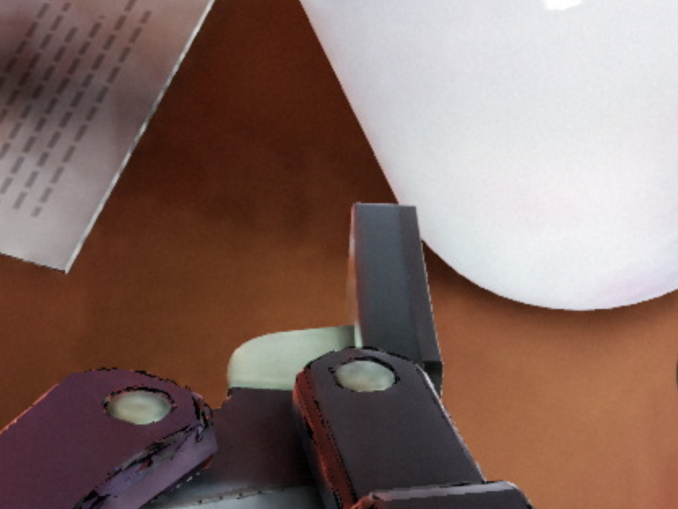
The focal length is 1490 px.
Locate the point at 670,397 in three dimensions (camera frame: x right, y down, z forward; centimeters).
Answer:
(6.5, 2.8, 29.8)

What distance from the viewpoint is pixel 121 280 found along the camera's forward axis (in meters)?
0.349

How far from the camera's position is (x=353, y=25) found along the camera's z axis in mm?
241

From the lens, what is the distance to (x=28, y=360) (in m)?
0.345

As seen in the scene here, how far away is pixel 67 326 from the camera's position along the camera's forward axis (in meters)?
0.347

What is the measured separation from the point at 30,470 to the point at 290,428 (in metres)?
0.025

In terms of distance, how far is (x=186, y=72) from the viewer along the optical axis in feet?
1.229

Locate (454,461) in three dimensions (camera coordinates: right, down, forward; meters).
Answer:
(0.009, 0.015, 0.113)

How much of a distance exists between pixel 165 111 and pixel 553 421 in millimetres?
130

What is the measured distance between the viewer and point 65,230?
1.177 feet

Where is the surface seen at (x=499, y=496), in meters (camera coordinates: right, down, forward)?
(0.011, 0.016, 0.102)

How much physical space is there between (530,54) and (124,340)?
144 millimetres

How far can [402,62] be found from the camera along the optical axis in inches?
9.54

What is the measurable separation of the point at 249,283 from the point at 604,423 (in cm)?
8.7

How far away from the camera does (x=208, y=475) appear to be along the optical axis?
119 millimetres

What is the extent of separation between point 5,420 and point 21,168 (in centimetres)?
6.8

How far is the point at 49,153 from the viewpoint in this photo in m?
0.372
